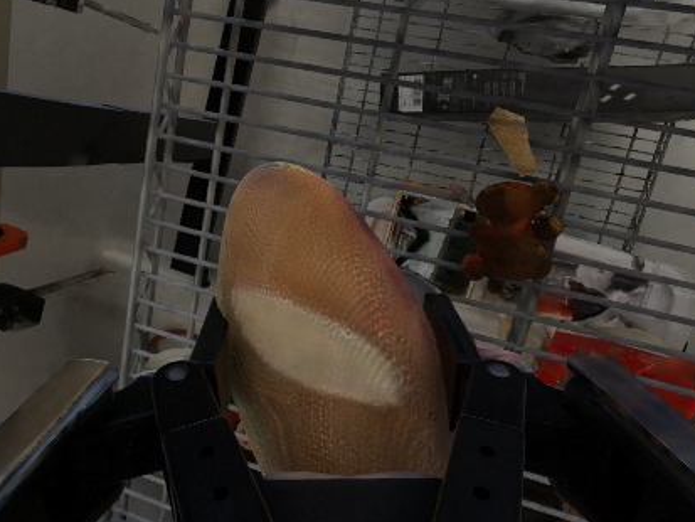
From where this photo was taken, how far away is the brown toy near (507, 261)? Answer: Judging by eye, the brown toy near (507, 261) is 27.9 cm from the camera.
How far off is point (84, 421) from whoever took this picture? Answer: Measured from the camera, point (84, 421) is 9.6 cm away.
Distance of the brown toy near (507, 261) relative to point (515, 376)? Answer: The estimated distance from the brown toy near (507, 261) to point (515, 376) is 17.4 cm.
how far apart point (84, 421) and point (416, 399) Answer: Measured in 3D, the distance from point (84, 421) to point (416, 399) is 7.4 cm.
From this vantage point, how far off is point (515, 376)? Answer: Point (515, 376) lies at roughly 11.4 cm from the camera.
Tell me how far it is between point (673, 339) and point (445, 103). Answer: The actual distance between point (673, 339) and point (445, 103) is close to 44.4 cm.
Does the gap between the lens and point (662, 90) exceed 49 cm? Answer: no
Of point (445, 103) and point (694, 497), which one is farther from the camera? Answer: Checking point (694, 497) against point (445, 103), the farther from the camera turns out to be point (445, 103).
